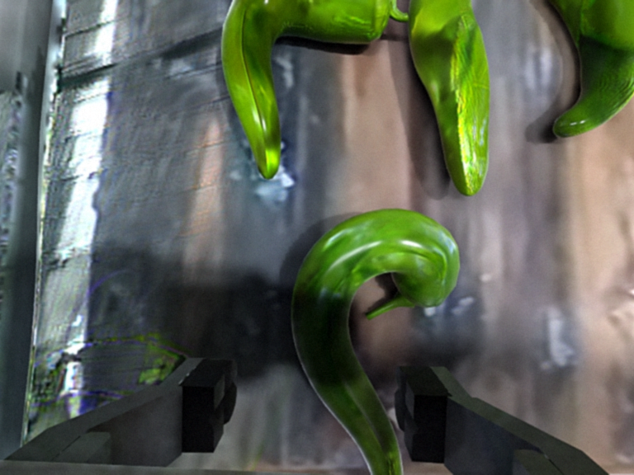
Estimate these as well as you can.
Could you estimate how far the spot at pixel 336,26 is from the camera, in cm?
~16.0 cm
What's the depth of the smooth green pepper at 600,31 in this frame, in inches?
~6.7 in
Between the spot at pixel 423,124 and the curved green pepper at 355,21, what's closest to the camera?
the curved green pepper at 355,21
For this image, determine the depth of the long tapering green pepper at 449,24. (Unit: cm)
~14.8 cm
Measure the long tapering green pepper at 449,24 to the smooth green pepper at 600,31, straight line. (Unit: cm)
~11.5 cm
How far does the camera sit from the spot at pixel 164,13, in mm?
~177 mm
